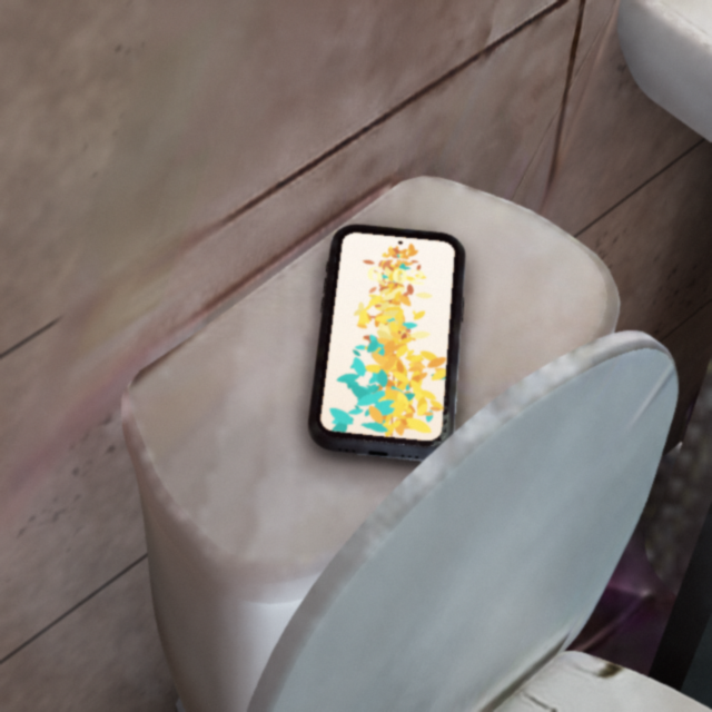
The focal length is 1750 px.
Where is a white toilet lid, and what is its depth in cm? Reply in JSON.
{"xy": [419, 567], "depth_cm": 98.1}
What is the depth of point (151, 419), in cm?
101.3
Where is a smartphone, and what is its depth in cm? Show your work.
Pixel: (387, 397)
Endpoints: (318, 335), (459, 349)
Apparent size = sqrt((459 - 318)**2 + (349 - 335)**2) = 142 px
Physical size ~ 8.4 cm
Distance = focal length * physical size / apparent size = 1750 * 8.4 / 142 = 103.5 cm
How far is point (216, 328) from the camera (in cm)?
105.4
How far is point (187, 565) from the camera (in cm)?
100.7
